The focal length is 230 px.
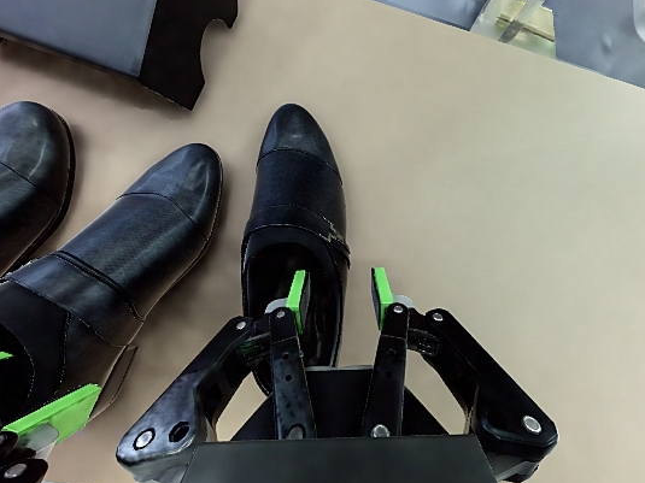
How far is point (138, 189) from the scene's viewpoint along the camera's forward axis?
0.224 meters

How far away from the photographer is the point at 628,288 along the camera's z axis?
0.241 m

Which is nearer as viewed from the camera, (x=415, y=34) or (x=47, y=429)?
(x=47, y=429)

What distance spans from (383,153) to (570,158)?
259 millimetres

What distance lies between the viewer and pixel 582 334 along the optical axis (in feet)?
0.773

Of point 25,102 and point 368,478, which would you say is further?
point 25,102

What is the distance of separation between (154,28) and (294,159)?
154 millimetres

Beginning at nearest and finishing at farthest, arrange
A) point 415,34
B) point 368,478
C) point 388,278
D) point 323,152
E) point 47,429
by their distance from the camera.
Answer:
point 368,478, point 47,429, point 323,152, point 388,278, point 415,34

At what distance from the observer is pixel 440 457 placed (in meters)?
0.038

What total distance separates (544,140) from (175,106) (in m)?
0.465

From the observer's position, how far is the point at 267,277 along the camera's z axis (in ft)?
0.698

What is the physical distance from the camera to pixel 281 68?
281 millimetres

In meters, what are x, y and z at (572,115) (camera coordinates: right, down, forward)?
(0.353, -0.180, 0.271)

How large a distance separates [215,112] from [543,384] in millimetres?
488

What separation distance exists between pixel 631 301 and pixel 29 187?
2.136ft

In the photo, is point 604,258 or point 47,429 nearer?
point 47,429

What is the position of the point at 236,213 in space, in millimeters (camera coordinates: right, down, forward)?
(-88, -33, 259)

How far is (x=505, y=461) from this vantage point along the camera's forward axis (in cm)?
6.6

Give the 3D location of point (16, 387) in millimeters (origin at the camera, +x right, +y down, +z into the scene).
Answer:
(-226, 108, 202)

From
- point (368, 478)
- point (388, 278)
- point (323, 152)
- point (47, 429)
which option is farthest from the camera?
point (388, 278)

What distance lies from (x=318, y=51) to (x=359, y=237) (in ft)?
0.804

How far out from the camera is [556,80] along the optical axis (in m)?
0.277

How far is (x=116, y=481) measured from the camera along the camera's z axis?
0.230m
